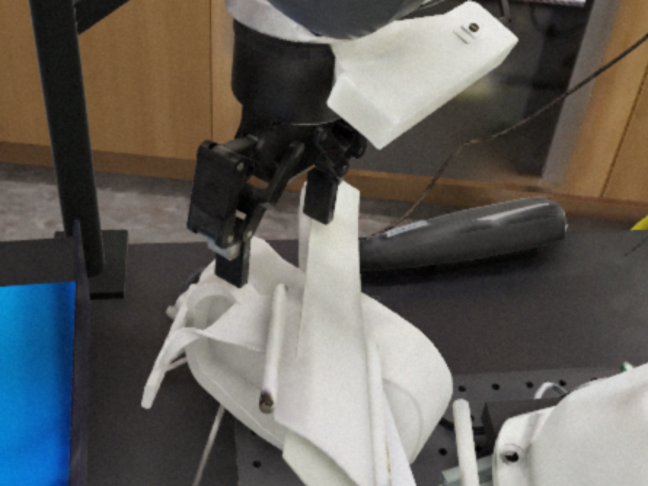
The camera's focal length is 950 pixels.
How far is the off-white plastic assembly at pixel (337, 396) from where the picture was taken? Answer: 557 millimetres
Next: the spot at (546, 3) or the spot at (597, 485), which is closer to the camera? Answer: the spot at (597, 485)
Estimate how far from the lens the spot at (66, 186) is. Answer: 689 millimetres
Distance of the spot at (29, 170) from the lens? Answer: 1974 millimetres
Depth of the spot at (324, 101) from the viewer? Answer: 524 millimetres
